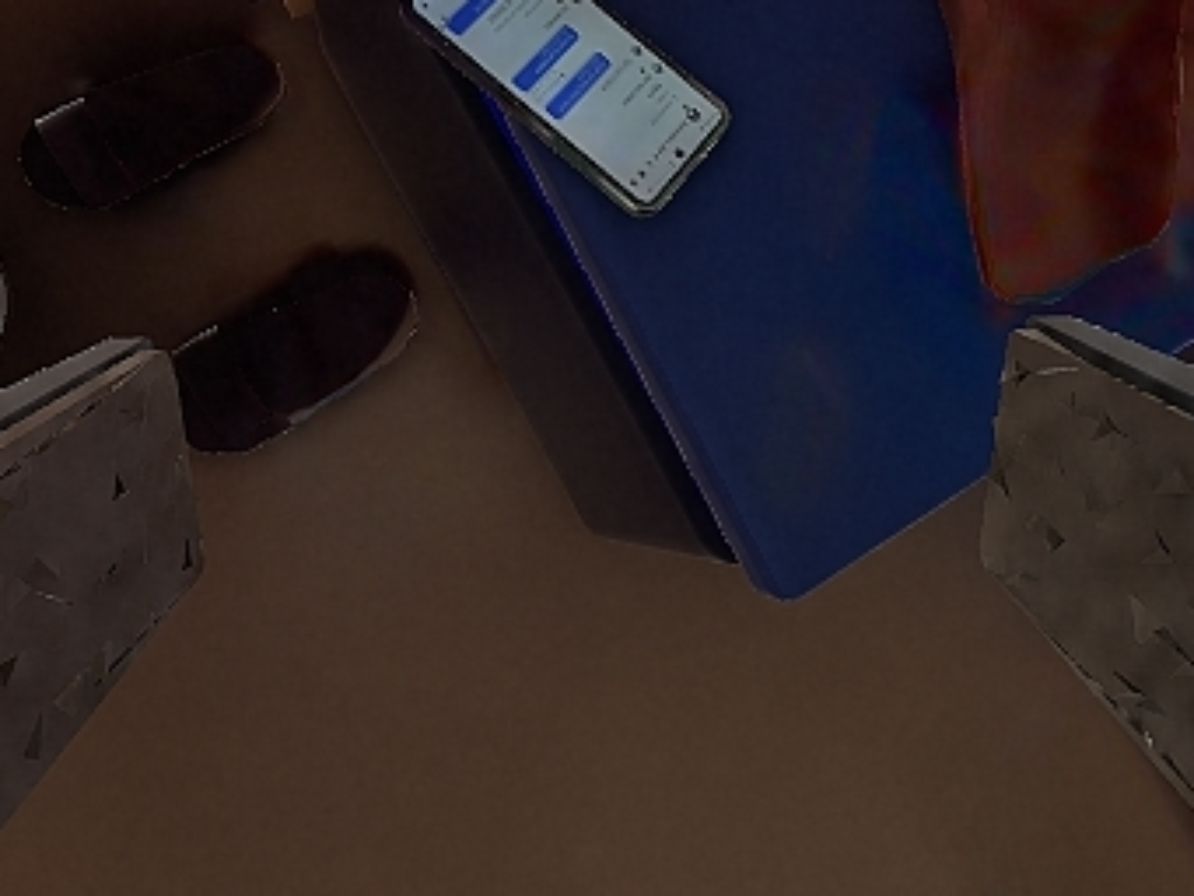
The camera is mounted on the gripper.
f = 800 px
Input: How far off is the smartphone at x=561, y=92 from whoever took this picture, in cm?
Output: 40.7 centimetres
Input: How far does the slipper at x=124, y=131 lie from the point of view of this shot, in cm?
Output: 74.9 centimetres
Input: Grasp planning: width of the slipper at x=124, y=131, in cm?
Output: 9.9 centimetres
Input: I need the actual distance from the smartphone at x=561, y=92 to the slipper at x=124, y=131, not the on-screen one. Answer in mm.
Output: 535 millimetres
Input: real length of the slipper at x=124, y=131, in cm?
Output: 24.7 centimetres
